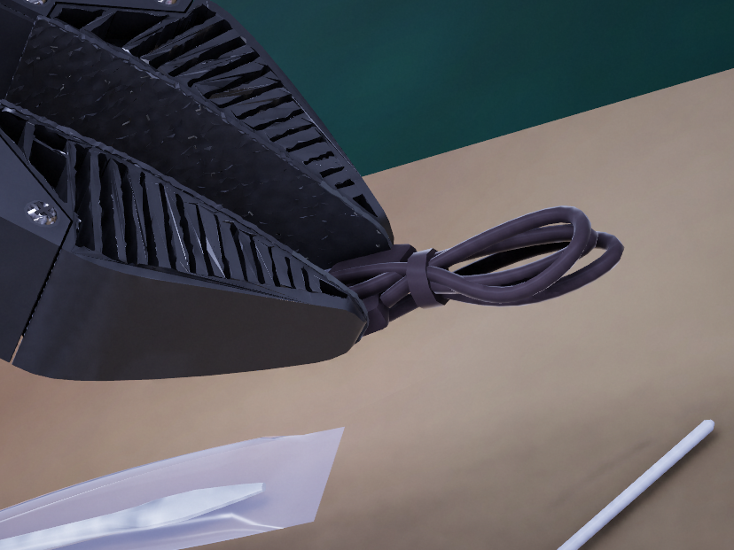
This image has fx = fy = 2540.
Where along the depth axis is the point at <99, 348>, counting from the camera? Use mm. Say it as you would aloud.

three hundred ninety-four millimetres

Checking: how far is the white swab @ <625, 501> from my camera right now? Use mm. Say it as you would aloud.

four hundred eighty millimetres

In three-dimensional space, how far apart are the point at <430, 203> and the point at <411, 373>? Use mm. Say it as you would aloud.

seventy-two millimetres

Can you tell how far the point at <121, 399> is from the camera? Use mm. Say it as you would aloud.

six hundred six millimetres

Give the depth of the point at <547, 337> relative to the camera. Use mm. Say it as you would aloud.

five hundred forty-four millimetres

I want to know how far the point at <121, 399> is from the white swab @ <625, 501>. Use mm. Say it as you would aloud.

one hundred sixty-six millimetres

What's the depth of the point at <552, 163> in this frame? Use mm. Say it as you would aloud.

six hundred six millimetres

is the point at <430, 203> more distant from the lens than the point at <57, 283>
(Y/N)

Y

